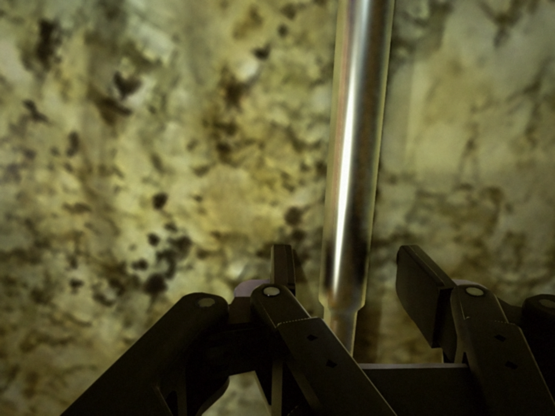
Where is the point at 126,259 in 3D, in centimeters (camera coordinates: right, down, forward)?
(-6.0, 2.1, 16.9)

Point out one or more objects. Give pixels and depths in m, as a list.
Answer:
- metal utensil (361, 92): 0.134 m

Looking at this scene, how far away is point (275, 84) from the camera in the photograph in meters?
0.151

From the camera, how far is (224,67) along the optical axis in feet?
0.488

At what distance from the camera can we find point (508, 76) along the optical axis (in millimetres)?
152

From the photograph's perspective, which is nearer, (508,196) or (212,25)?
(212,25)

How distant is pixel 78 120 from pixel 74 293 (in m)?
0.071

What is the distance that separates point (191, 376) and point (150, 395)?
37 millimetres

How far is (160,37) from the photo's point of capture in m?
0.146

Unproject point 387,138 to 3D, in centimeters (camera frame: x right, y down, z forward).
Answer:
(4.1, -2.6, 15.7)

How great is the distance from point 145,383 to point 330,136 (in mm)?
95

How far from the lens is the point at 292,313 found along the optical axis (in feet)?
0.355

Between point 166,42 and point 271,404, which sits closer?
point 271,404

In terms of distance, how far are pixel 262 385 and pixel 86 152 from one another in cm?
10.4

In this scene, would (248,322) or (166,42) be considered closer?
(248,322)

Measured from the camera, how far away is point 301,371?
0.271ft

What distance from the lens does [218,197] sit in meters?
0.163

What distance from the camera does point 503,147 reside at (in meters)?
0.159
